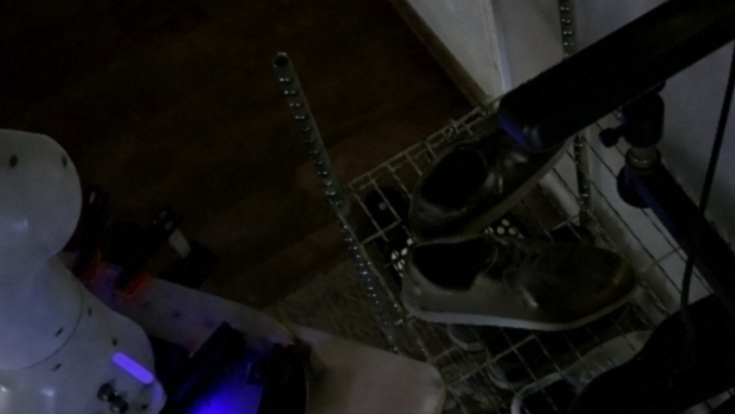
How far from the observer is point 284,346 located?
125.4 centimetres

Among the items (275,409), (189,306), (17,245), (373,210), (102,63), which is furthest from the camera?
(102,63)

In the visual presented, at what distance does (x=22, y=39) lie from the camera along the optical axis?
273.8cm

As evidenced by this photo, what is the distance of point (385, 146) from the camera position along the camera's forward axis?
2403 mm

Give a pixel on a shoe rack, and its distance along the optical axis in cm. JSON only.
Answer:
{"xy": [342, 213], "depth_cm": 166.1}

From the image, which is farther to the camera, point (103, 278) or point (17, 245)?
point (103, 278)

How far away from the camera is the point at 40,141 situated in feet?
3.05

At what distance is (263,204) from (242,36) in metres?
0.44

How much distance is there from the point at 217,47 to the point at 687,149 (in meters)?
1.31

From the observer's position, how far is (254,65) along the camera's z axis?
2.57 metres

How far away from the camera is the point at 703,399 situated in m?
1.39

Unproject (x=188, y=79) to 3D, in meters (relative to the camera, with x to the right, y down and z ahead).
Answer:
(-0.379, -0.270, 2.587)

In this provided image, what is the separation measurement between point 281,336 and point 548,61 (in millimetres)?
814

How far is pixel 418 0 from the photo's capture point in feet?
7.95

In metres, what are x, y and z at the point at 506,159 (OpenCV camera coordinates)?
(0.176, -0.061, 1.530)

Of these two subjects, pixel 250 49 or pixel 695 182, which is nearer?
pixel 695 182

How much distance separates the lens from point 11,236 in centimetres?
90.6

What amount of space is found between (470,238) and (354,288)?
2.562 ft
